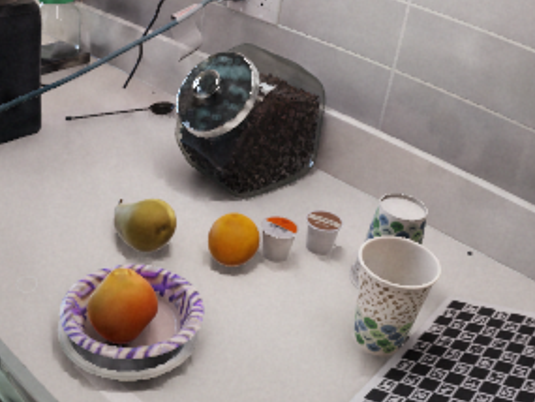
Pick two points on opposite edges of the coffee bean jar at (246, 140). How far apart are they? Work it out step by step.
True size ≈ 20.3 cm
Edge pixels: (215, 182), (301, 67)
Apparent size = √((301 - 215)² + (182 - 67)²) = 144 px
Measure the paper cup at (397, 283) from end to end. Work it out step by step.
True size ≈ 12.9 cm
Edge pixels: (392, 354), (401, 238)
Apparent size = √((401 - 392)² + (354 - 238)²) = 116 px
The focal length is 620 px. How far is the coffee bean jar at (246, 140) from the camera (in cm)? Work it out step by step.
Depth = focal length × true size / apparent size = 620 × 20.3 / 144 = 87.4 cm
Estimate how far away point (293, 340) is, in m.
0.673
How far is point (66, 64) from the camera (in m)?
1.181
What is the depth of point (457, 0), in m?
0.800
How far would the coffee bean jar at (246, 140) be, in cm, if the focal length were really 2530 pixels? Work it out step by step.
Depth = focal length × true size / apparent size = 2530 × 20.3 / 144 = 356.7 cm
